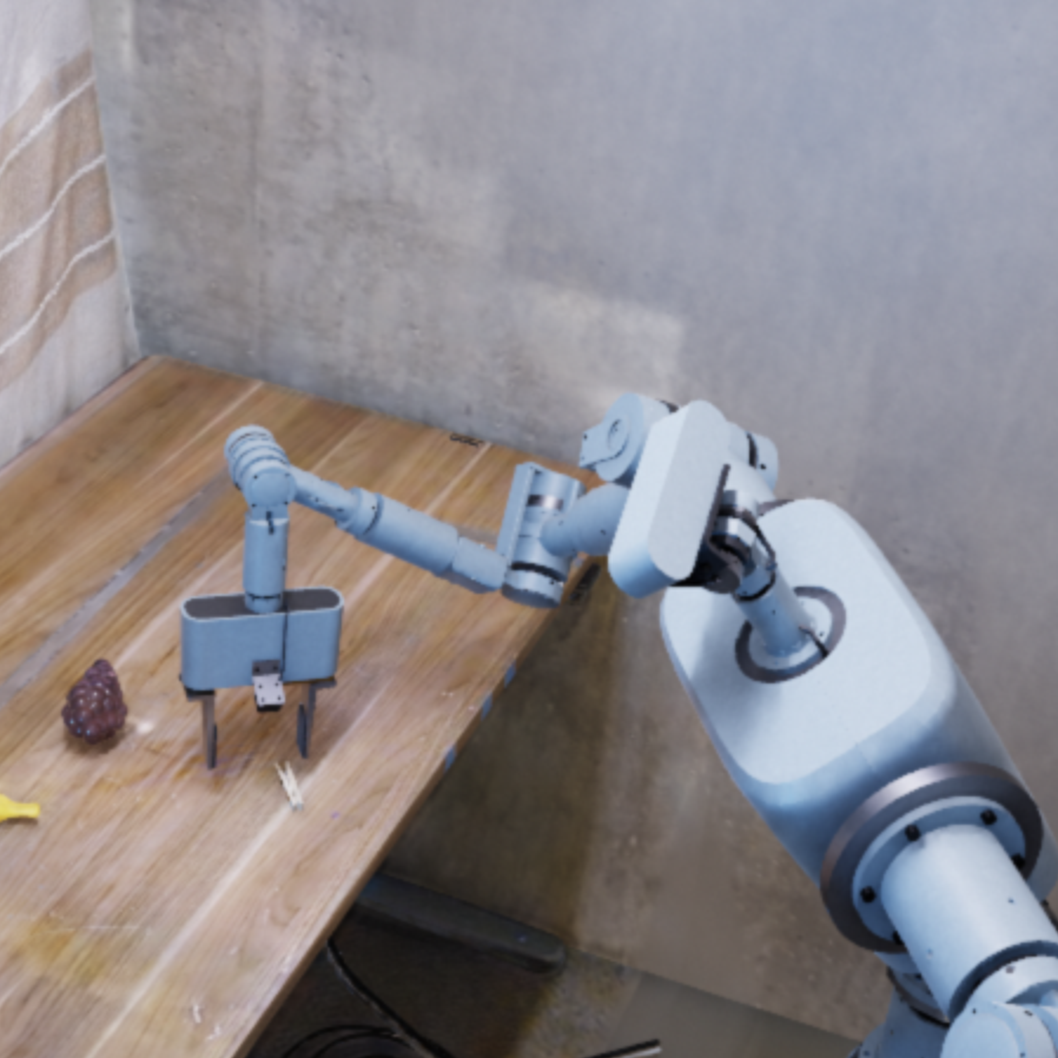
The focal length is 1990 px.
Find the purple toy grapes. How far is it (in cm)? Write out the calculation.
Pixel: (97, 722)
Opposite edges: (71, 737), (119, 680)
Apparent span = sqrt((119 - 71)^2 + (737 - 680)^2) = 75 px
Real span ≈ 7.9 cm
Depth = focal length * real span / apparent span = 1990 * 7.9 / 75 = 209.6 cm
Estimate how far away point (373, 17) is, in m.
2.487
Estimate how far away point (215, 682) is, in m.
1.984
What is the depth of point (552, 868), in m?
3.080
